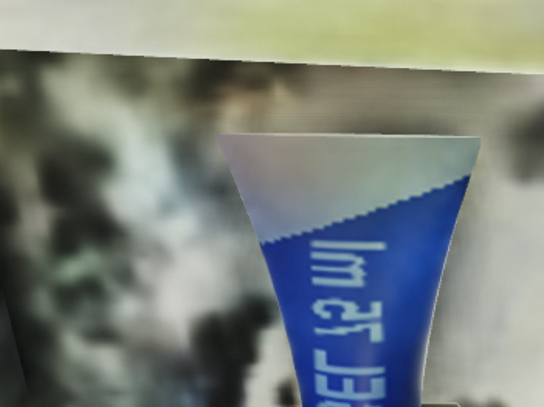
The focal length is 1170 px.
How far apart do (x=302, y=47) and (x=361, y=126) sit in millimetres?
34

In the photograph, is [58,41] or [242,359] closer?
[58,41]

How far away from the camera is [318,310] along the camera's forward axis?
5.48 inches

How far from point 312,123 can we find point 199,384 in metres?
0.046

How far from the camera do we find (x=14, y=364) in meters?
0.174

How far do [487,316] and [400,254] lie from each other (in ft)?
0.101

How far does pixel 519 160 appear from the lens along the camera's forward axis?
14.9 centimetres

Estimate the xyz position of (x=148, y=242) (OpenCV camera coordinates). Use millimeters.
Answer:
(-17, 5, 163)

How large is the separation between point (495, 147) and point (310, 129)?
0.024 metres

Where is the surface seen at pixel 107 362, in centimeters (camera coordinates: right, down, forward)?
(-2.4, 2.3, 17.3)

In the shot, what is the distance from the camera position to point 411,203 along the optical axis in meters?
0.135

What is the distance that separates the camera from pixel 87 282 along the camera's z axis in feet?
0.549

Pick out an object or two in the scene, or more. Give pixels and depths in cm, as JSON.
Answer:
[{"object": "small blue tube", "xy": [369, 290], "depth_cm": 13.7}]

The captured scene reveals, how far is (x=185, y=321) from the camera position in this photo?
16.8 cm

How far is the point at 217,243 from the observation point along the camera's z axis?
0.530 feet

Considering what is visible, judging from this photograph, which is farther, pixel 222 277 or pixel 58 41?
pixel 222 277

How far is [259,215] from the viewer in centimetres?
14.1

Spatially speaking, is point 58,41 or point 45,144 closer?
point 58,41
